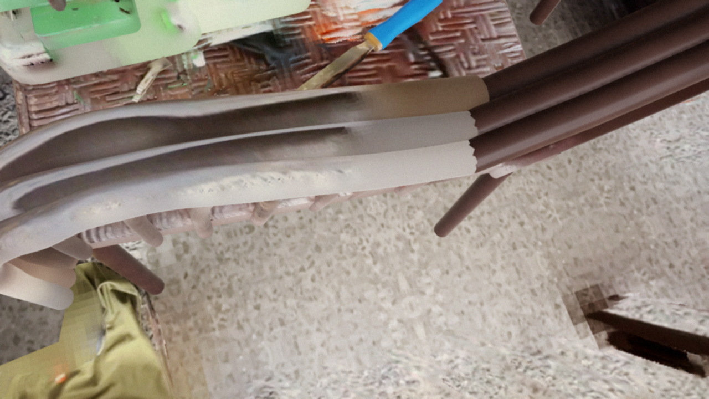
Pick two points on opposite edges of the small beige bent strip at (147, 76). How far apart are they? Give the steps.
Actual span ~ 4.0 cm
Opposite edges: (137, 87), (166, 58)
Apparent span = sqrt((166 - 137)**2 + (87 - 58)**2) = 41 px
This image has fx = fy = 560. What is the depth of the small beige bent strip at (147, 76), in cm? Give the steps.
Depth = focal length * actual span / apparent span = 560 * 4.0 / 41 = 54.6 cm
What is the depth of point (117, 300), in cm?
80.0
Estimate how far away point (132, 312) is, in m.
0.798
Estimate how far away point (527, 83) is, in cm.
31.7
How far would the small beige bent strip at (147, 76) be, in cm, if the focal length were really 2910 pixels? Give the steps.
Depth = focal length * actual span / apparent span = 2910 * 4.0 / 41 = 283.9 cm
